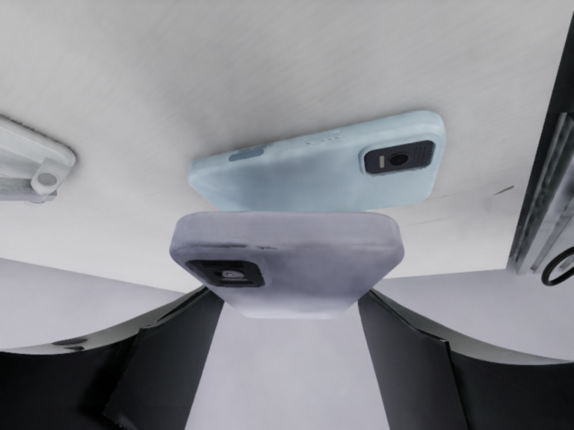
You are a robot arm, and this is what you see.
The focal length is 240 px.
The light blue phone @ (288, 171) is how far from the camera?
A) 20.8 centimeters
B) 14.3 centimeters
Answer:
B)
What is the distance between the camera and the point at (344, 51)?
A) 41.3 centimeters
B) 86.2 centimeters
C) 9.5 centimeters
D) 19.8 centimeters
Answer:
C)
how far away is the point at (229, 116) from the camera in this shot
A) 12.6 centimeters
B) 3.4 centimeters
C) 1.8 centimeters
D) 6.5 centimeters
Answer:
A)
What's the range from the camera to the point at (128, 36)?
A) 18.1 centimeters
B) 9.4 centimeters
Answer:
B)
